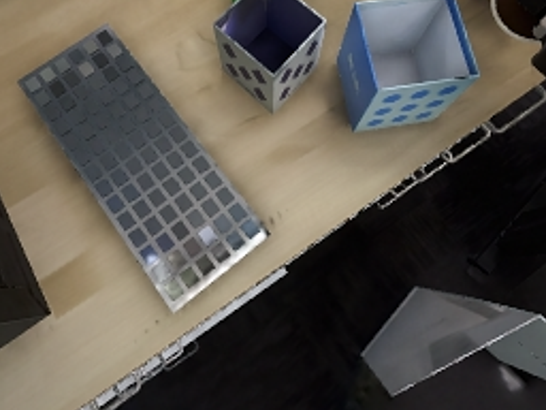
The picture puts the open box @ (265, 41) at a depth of 42 cm.
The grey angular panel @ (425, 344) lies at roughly 92 cm from the camera.
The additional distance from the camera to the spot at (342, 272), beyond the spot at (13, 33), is 82 cm.
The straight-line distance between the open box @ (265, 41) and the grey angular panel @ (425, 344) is 83 cm.
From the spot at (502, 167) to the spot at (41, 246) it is 142 cm.
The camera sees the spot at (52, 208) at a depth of 38 cm.
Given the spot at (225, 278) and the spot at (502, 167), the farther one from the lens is the spot at (502, 167).
